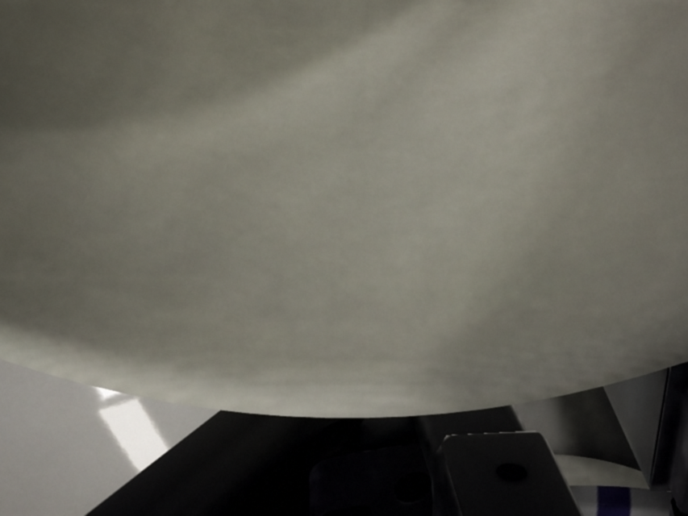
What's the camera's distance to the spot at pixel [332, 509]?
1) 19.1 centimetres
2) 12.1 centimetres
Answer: 2) 12.1 centimetres
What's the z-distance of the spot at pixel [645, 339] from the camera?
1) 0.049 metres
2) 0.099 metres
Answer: 1) 0.049 metres
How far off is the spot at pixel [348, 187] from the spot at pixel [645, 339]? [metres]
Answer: 0.023 metres
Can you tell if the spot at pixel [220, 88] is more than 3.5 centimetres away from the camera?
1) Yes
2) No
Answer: 1) Yes
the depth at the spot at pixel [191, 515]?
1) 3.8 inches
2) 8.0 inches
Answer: 1) 3.8 inches
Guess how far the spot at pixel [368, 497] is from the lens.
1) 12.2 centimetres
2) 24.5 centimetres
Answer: 1) 12.2 centimetres
